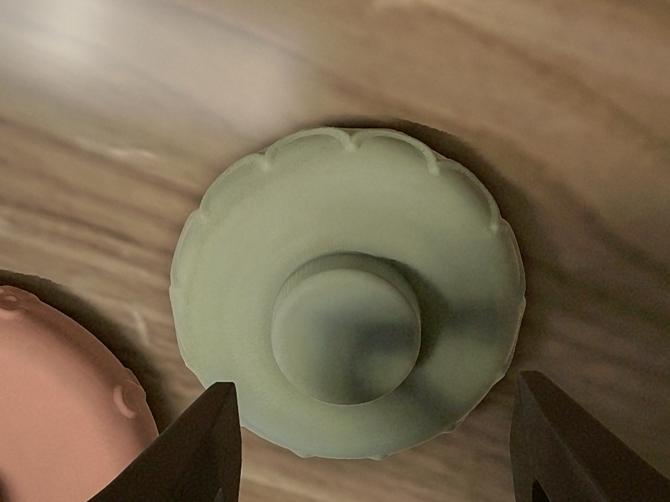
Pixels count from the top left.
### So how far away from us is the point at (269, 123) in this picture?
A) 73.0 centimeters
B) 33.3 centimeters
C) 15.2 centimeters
C

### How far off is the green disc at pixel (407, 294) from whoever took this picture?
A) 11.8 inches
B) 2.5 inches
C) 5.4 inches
C

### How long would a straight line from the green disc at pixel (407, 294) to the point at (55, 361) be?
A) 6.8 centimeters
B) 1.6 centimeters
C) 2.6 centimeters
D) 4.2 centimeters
A

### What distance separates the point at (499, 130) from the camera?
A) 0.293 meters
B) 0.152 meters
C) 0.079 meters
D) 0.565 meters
B

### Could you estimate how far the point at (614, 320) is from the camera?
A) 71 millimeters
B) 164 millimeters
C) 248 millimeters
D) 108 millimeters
B

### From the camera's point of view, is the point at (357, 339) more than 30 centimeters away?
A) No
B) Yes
A

